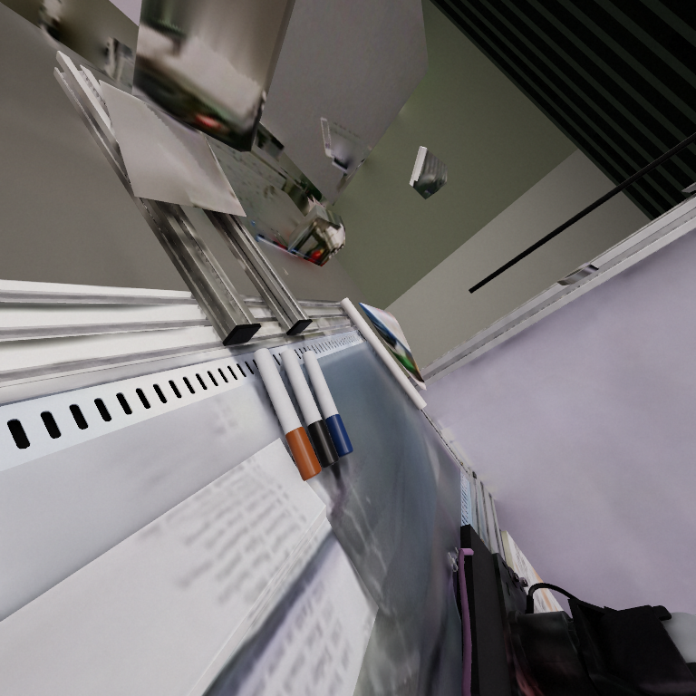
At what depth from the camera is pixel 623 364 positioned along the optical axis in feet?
1.404

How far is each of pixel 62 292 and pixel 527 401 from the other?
696mm

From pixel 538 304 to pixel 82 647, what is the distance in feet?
2.052

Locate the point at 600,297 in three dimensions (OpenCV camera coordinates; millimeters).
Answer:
(461, -92, 427)

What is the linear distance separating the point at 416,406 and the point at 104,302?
51.3 cm

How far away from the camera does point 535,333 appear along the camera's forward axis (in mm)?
476

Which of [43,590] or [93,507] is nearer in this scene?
[43,590]

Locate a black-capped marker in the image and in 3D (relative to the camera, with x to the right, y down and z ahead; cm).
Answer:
[320, 427], at (-3.0, 8.5, 25.2)

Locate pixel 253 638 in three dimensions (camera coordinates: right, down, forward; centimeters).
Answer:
(-5.5, 16.8, 13.5)

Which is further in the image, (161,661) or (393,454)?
(393,454)

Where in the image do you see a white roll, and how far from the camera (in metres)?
(359, 321), 0.546 metres

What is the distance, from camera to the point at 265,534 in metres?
0.168

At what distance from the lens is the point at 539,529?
52.5 cm

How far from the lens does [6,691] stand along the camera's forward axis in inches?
3.31

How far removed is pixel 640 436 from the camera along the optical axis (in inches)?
17.02

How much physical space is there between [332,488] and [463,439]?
44.6cm

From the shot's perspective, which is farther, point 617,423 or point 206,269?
point 617,423

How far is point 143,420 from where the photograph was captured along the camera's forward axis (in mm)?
161

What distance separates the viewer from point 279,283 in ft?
1.172
